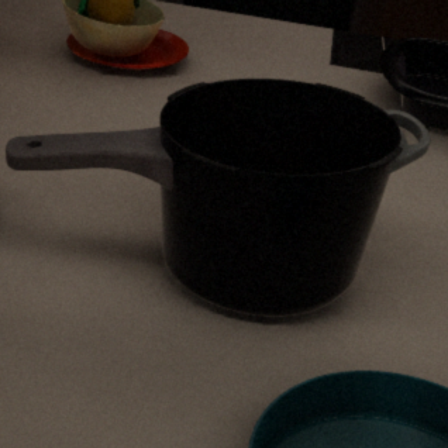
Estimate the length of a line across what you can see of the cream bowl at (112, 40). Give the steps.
Physical span ≈ 7.0 cm
Edges: (70, 28), (159, 28)
Span in pixels = 159 − 70 = 89 px
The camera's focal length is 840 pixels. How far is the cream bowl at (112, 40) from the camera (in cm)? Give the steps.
Distance from the camera = focal length × physical span ÷ span in pixels = 840 × 7.0 ÷ 89 = 66.1 cm
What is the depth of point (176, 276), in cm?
42.3
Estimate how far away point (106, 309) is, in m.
0.409
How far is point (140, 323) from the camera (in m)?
0.404
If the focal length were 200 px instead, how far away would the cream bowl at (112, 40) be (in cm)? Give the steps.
Distance from the camera = focal length × physical span ÷ span in pixels = 200 × 7.0 ÷ 89 = 15.7 cm
